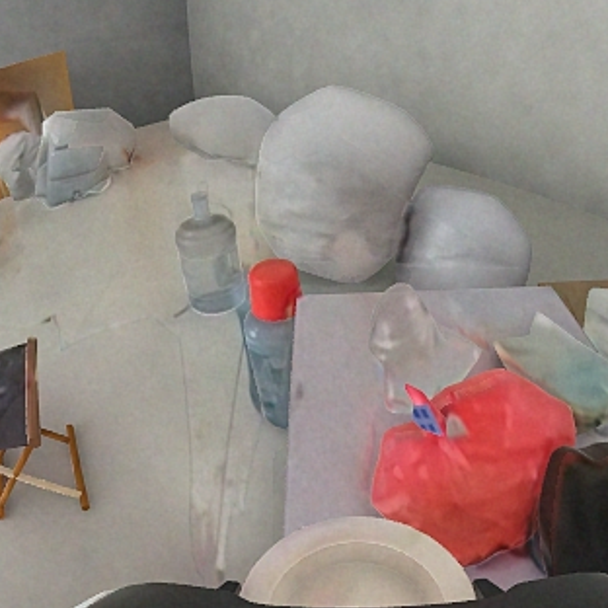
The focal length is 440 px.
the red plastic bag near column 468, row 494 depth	14.6 inches
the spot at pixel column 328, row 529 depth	5.0 inches
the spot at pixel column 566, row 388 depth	19.6 inches
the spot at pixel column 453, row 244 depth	42.9 inches
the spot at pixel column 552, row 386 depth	19.8 inches
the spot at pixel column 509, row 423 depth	16.0 inches
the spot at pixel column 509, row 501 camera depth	14.2 inches
